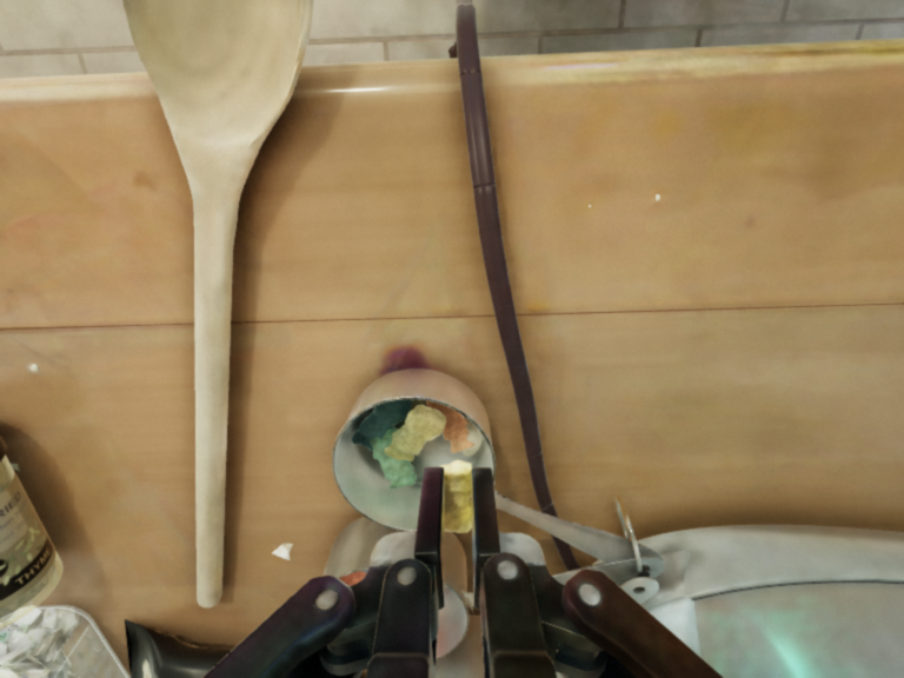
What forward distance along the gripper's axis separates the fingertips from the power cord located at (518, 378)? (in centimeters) 1.6 centimeters from the fingertips.
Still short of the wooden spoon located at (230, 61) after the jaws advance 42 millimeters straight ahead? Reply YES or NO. NO
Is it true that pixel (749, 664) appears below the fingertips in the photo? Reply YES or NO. YES.
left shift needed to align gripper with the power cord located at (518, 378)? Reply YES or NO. NO
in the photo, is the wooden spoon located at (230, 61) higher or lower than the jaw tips In the photo, the wooden spoon located at (230, 61) appears higher than the jaw tips.
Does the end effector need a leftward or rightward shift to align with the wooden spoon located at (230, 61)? Left, that's it.
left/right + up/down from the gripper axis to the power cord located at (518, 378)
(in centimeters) The gripper should go 2.2 centimeters right and 3.5 centimeters up.
